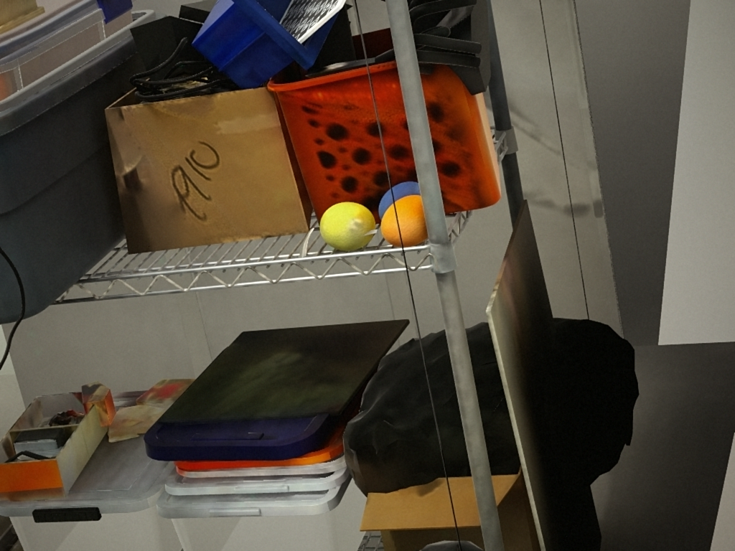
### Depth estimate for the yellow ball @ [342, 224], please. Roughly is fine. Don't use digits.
One hundred ninety-nine centimetres.

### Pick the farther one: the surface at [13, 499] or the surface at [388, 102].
The surface at [13, 499].

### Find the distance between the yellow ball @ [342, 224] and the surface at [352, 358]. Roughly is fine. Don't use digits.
Fifty-seven centimetres.

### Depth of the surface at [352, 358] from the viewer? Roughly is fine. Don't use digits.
Two hundred fifty-two centimetres.

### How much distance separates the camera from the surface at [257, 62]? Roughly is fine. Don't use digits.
Two hundred three centimetres.

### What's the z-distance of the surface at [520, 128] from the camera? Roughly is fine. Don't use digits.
Three hundred five centimetres.

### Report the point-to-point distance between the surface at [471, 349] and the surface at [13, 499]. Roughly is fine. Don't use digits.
Seventy-four centimetres.

